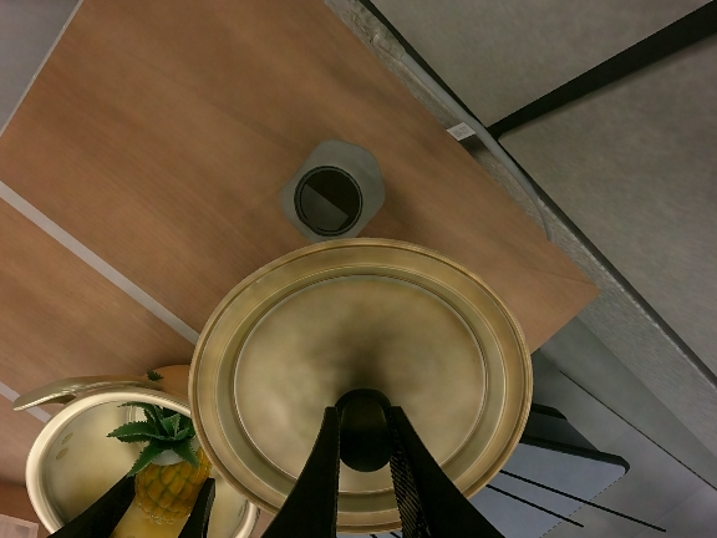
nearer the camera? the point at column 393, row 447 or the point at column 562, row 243 The point at column 393, row 447
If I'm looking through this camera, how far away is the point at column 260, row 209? 22.2 cm
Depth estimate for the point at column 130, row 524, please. 22.1 cm
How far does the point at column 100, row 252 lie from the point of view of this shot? 21.9 cm
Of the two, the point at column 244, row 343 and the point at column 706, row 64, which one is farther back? The point at column 244, row 343
